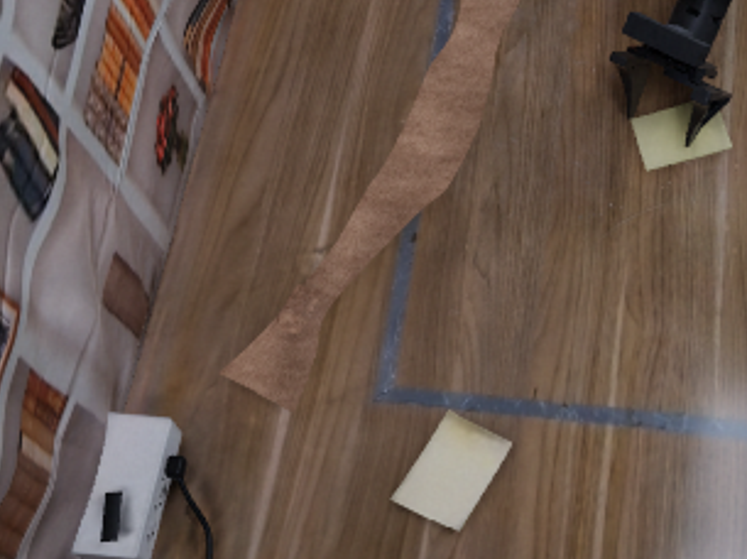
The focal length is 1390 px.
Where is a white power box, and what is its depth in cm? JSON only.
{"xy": [145, 484], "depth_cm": 138.8}
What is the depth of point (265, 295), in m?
1.55
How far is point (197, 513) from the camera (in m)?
1.40
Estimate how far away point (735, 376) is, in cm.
148.9
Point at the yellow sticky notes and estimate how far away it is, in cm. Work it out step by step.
Location: (464, 479)
Endpoints: (424, 517), (478, 427)
Size in pixels = sqrt((478 - 424)^2 + (517 - 427)^2) = 105 px
Real size: about 10.5 cm
Depth = focal length * real size / size in pixels = 1390 * 10.5 / 105 = 139.0 cm
